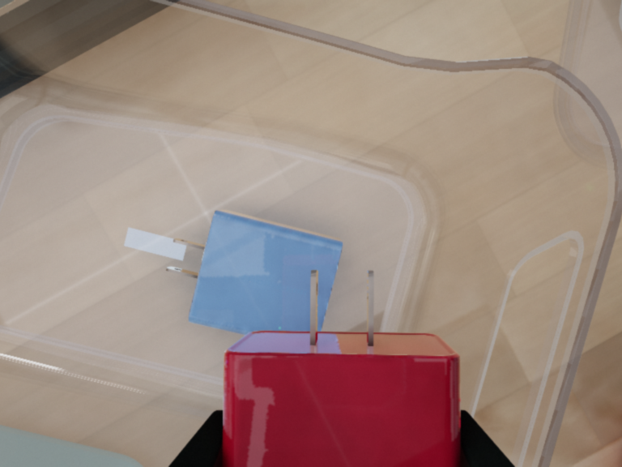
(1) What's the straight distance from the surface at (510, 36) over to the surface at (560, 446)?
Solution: 0.206 meters.
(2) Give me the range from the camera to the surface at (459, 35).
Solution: 0.215 meters.
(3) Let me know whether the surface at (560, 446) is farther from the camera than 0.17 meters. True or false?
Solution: True.
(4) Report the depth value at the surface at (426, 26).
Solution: 0.215 meters.
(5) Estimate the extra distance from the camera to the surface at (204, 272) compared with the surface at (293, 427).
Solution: 0.097 meters.
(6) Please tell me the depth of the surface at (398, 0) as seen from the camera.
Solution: 0.215 meters.
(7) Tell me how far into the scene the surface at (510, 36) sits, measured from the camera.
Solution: 0.215 meters.
